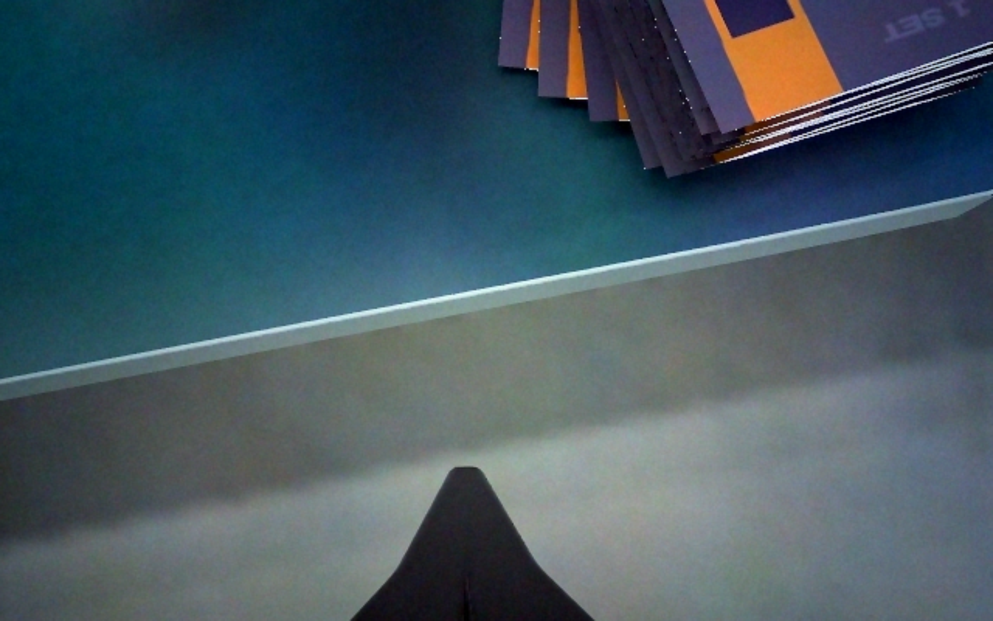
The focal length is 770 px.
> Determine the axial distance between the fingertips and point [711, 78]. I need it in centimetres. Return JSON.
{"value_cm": 17.2}
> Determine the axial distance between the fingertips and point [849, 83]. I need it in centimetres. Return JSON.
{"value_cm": 16.9}
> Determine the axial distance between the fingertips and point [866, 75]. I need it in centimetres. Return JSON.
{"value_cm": 17.1}
